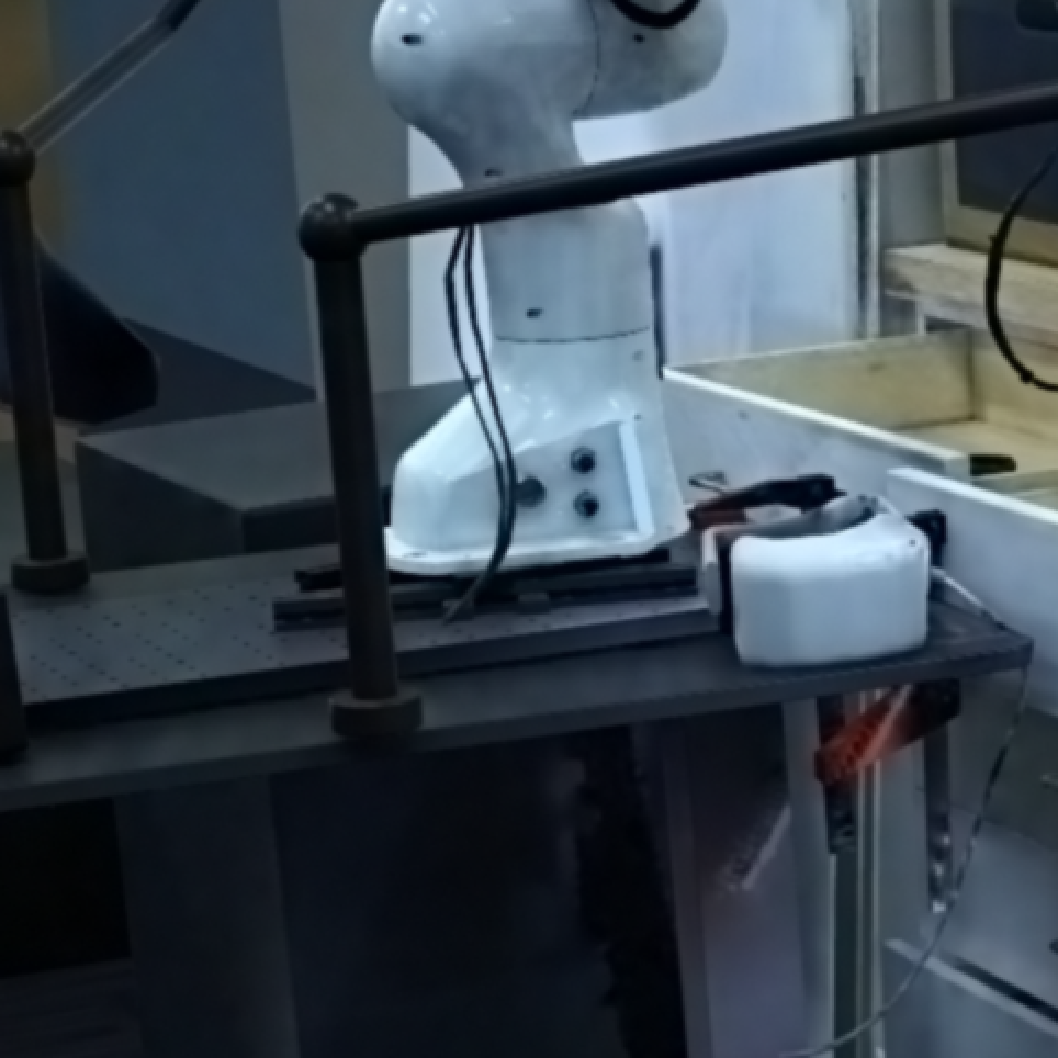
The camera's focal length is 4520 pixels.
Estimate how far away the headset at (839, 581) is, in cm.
288.2
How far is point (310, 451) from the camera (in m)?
4.040
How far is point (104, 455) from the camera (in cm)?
414.4
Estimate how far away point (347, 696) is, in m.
2.738
